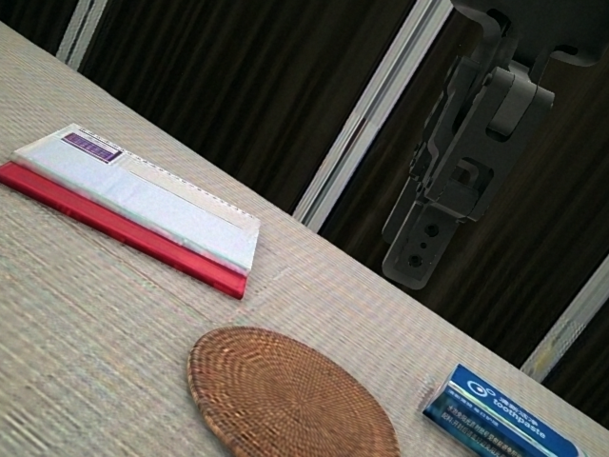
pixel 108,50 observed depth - 117.8cm
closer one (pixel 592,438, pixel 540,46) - pixel 540,46
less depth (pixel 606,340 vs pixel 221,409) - pixel 221,409
